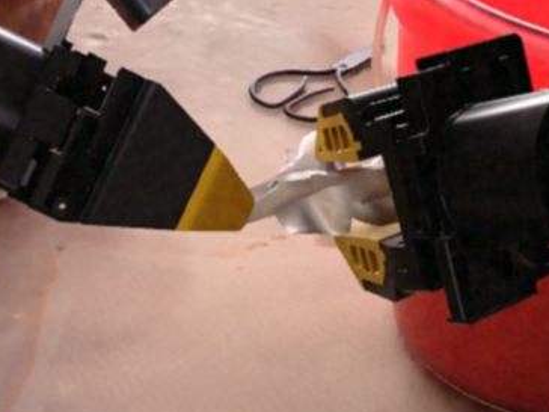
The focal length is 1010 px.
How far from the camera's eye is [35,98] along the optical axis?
14.83 inches

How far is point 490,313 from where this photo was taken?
0.39 m

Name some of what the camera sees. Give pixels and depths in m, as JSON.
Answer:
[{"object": "black shears", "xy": [340, 70], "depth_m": 1.091}]

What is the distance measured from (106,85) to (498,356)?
328 mm

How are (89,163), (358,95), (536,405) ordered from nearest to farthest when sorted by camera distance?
(89,163), (358,95), (536,405)

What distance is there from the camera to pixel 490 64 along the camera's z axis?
406mm

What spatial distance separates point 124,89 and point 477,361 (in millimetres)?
382

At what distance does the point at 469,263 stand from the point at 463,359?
31.1cm

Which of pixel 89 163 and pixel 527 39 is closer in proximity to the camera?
pixel 89 163

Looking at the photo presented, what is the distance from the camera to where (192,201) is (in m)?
0.38

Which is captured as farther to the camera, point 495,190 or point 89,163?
point 89,163

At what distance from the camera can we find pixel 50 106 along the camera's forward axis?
0.38 meters

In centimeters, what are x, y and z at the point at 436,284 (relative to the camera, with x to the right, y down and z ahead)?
(6.3, 3.1, 40.0)

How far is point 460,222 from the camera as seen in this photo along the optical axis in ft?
1.25

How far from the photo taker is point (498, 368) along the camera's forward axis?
2.193ft

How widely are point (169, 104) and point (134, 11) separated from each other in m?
0.05

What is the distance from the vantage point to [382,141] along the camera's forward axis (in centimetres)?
39.1

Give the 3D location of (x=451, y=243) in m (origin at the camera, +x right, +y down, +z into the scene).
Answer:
(0.066, 0.014, 0.383)
